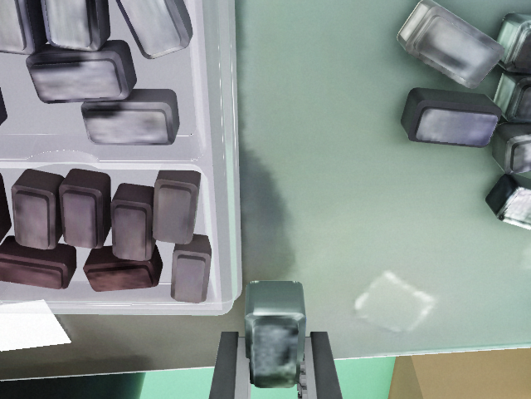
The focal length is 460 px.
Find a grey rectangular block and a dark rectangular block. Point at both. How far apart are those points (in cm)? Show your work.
Grey rectangular block: at (445, 30), depth ≈ 12.7 cm
Dark rectangular block: at (271, 339), depth ≈ 10.7 cm
Gap in the image plane ≈ 9.3 cm
Depth gap = 12.7 − 10.7 = 2.0 cm
Straight-line distance = √(gap in the image plane² + depth gap²) = √(9.3² + 2.0²) = 9.5 cm
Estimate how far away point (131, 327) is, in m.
0.218
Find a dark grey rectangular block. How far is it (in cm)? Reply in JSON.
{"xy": [70, 80], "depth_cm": 13.0}
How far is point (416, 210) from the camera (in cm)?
17.9
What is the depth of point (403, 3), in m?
0.136
